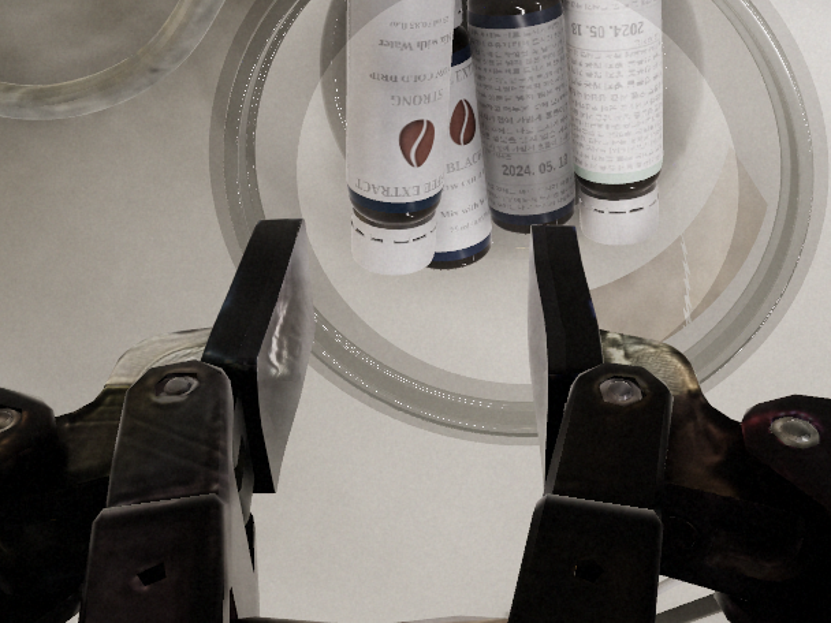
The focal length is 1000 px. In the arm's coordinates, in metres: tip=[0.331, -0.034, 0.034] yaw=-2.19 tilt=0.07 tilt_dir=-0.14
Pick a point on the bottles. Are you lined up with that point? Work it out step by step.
Bottles: at (530, 183)
Where the gripper would land: (453, 73)
Offset right in the picture ≈ 0.019 m
Offset up in the picture ≈ -0.028 m
Picture right, in the arm's axes = (cos(yaw), sin(yaw)) = (cos(-2.19), sin(-2.19)) = (-0.580, -0.814)
Picture up, in the arm's axes = (-sin(yaw), cos(yaw)) = (0.814, -0.580)
Move = offset right × picture right + offset up × picture up = 0.019 × (-0.580, -0.814) + (-0.028) × (0.814, -0.580) = (-0.034, 0.001) m
Target = tip + move = (0.331, -0.034) + (-0.034, 0.001) = (0.297, -0.033) m
Length of the move = √((-0.034)² + 0.001²) = 0.034 m
Lined up (within 0.02 m)? 0.034 ≥ 0.02, so no
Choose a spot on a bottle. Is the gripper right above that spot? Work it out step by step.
Bottle: at (599, 32)
Where the gripper would land: (453, 73)
Offset right in the picture ≈ 0.035 m
Offset up in the picture ≈ 0.011 m
Picture right, in the arm's axes = (cos(yaw), sin(yaw)) = (cos(-2.19), sin(-2.19)) = (-0.580, -0.814)
Picture up, in the arm's axes = (-sin(yaw), cos(yaw)) = (0.814, -0.580)
Move = offset right × picture right + offset up × picture up = 0.035 × (-0.580, -0.814) + 0.011 × (0.814, -0.580) = (-0.011, -0.035) m
Target = tip + move = (0.331, -0.034) + (-0.011, -0.035) = (0.320, -0.069) m
Length of the move = √((-0.011)² + (-0.035)²) = 0.037 m
Lined up (within 0.02 m)? 0.037 ≥ 0.02, so no
